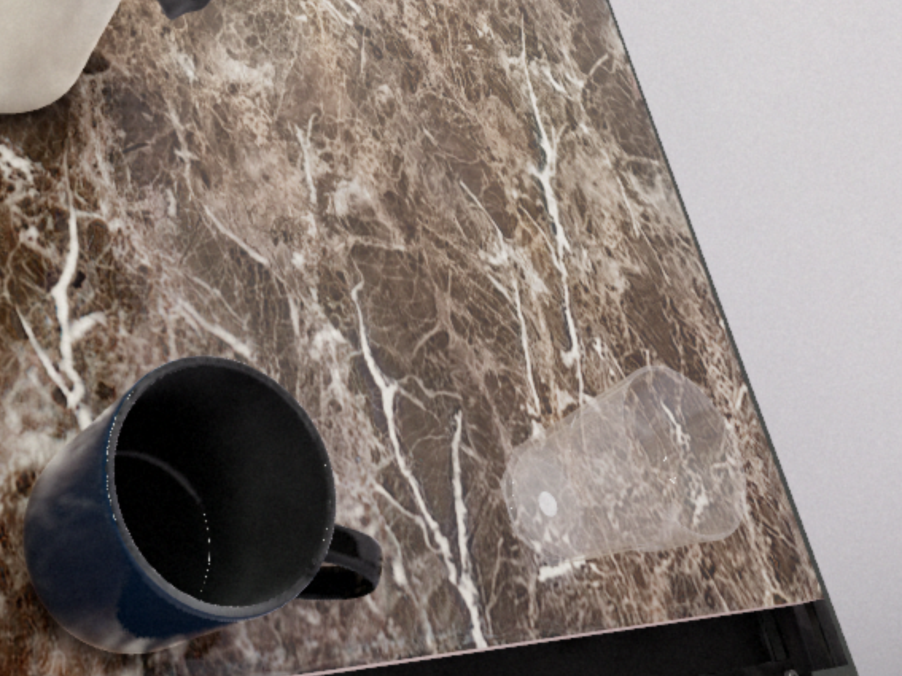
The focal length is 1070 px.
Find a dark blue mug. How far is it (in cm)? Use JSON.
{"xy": [148, 559], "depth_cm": 41.5}
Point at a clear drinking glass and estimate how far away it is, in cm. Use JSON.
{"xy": [619, 482], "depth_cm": 47.8}
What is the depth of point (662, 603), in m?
0.58
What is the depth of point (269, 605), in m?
0.35
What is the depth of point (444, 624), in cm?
49.2
